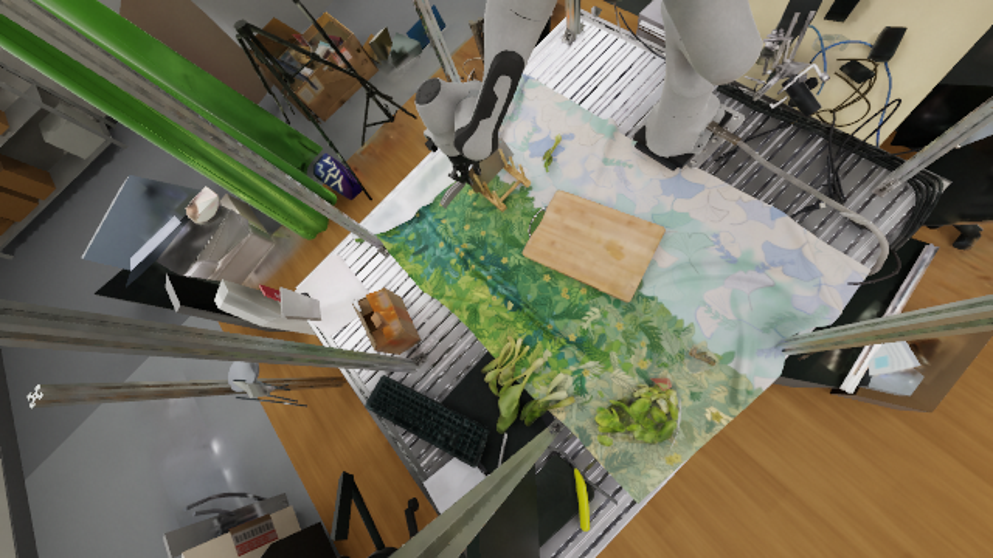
true width of the black keyboard (centimetres) ... 11
the patterned tablecloth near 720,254 z-depth (centimetres) ... 93
estimated depth of the wooden cutting board near 604,242 (centimetres) ... 100
